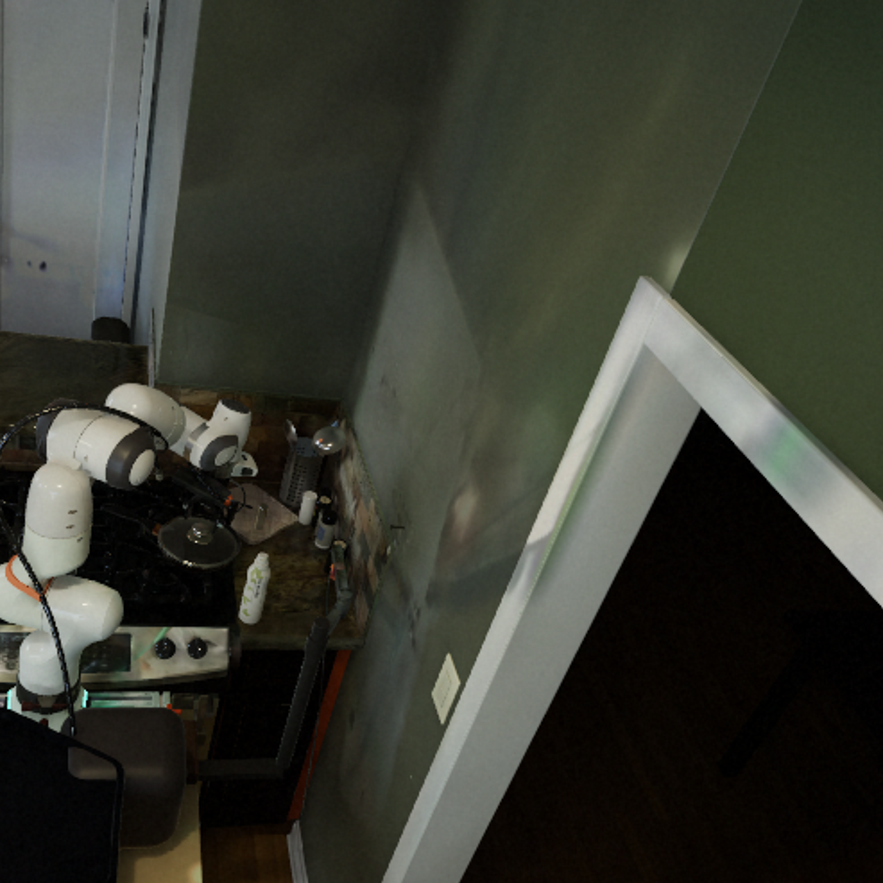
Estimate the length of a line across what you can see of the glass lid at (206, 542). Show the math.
Actual size ≈ 18.8 cm
Opposite edges: (159, 542), (236, 542)
Apparent size = 236 - 159 = 77 px
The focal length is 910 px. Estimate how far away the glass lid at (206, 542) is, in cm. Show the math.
Distance = focal length · actual size / apparent size = 910 · 18.8 / 77 = 222.2 cm
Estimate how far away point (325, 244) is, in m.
2.27
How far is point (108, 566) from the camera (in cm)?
216.2
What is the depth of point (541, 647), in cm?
150.0
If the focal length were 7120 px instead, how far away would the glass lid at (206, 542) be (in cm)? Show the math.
Distance = focal length · actual size / apparent size = 7120 · 18.8 / 77 = 1738.4 cm
